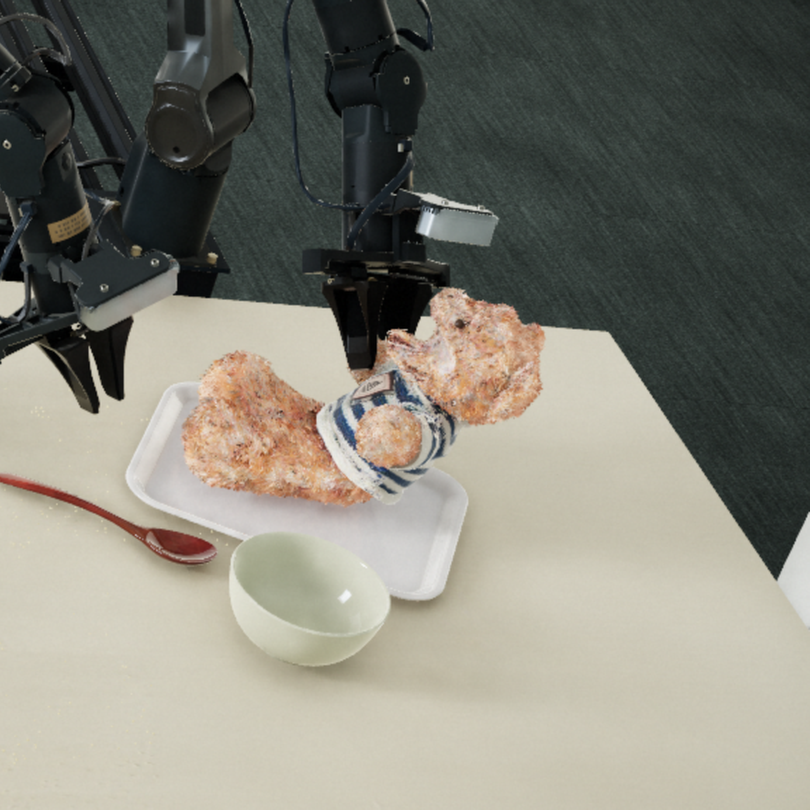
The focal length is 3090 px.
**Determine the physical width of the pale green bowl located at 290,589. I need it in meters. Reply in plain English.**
Measured across, the pale green bowl located at 290,589 comes to 0.12 m.

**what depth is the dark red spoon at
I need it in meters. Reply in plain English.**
As far as I can tell, the dark red spoon is 2.33 m from the camera.

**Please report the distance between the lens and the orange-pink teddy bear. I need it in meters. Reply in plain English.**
The camera sees the orange-pink teddy bear at a depth of 2.38 m.

